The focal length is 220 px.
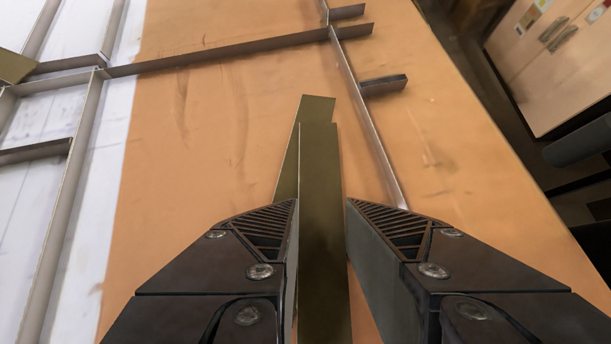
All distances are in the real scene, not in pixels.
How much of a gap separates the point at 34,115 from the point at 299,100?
19.3 cm

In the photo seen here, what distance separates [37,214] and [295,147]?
0.506ft

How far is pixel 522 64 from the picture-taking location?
1265 mm

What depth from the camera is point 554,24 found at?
109.5 centimetres

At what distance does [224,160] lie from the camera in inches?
5.35

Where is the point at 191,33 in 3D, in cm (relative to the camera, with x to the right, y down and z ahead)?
(-9.7, -11.9, 18.9)

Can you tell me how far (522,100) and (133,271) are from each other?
1.843 m

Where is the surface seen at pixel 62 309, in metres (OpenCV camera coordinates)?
(-0.117, 0.067, 0.107)

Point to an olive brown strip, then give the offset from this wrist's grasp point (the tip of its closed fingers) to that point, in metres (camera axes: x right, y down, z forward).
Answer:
(14,73), offset (-0.225, -0.099, 0.055)

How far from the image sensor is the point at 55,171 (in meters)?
0.139

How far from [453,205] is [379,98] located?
7.9cm

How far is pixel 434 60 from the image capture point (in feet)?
0.526

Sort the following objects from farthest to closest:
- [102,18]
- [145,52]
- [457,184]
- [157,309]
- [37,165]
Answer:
[102,18] > [145,52] > [37,165] > [457,184] > [157,309]

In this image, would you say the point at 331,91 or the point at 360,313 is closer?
the point at 360,313

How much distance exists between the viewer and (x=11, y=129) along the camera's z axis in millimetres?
156

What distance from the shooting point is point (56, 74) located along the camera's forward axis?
0.177m

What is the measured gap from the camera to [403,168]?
12.7 centimetres

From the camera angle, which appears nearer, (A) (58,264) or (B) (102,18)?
(A) (58,264)
